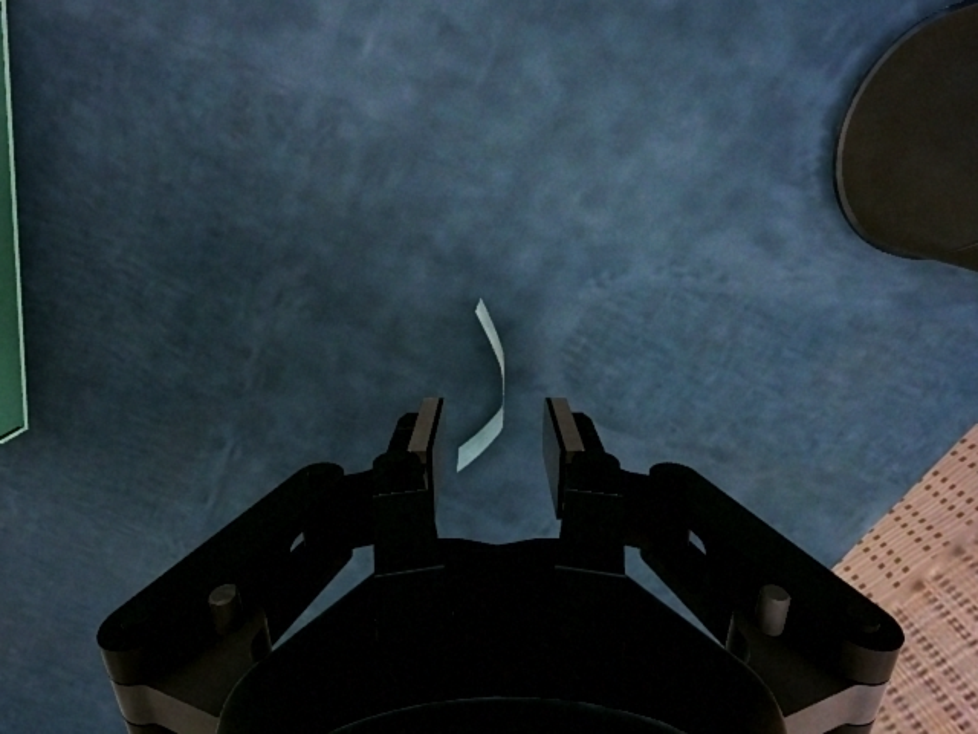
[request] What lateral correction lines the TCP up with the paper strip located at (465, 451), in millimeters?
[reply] 12 millimeters left.
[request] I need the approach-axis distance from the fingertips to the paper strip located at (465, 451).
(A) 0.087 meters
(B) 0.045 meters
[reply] B
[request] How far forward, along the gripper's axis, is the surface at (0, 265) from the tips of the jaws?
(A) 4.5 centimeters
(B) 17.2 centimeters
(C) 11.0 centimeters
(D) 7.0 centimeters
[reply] A
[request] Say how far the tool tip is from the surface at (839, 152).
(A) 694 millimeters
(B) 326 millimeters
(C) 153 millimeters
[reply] C
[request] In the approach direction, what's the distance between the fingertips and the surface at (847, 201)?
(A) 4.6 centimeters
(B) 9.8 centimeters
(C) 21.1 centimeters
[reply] A
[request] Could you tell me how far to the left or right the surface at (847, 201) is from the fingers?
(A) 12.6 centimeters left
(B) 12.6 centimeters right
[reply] B
